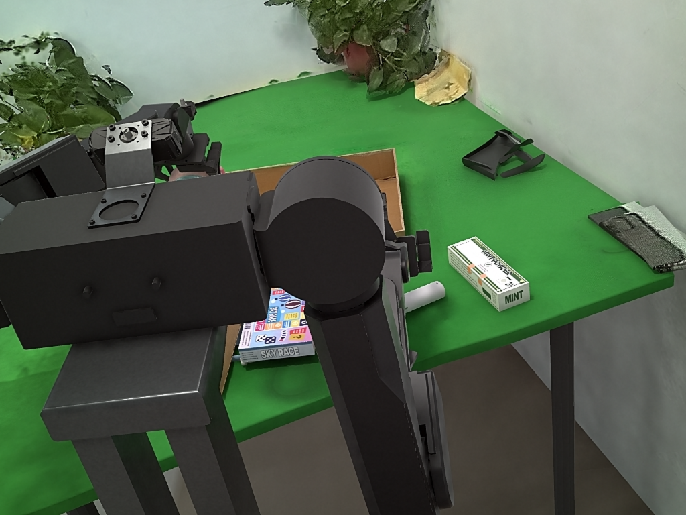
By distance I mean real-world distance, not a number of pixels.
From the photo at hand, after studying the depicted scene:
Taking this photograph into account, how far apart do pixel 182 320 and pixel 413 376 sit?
345 millimetres

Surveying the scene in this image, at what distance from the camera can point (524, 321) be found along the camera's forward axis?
1.32 m

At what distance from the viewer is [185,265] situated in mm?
775

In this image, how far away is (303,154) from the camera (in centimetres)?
198.8

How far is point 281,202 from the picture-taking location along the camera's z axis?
78.6cm

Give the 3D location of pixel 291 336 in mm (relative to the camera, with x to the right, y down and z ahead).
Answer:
(-84, 128, 1302)

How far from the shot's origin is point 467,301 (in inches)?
54.52

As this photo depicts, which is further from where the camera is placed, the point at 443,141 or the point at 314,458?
the point at 314,458

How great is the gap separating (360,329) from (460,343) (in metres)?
0.50

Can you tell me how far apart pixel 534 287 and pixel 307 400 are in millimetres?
445

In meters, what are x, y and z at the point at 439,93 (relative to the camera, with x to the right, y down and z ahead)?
(0.258, -0.437, 2.149)

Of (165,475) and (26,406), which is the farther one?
(165,475)

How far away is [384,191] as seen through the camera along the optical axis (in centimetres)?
173.7

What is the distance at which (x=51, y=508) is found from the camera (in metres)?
1.16

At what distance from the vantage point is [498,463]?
6.908ft

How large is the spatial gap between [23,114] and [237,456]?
1.45 metres

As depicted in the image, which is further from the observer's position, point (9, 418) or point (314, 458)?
point (314, 458)
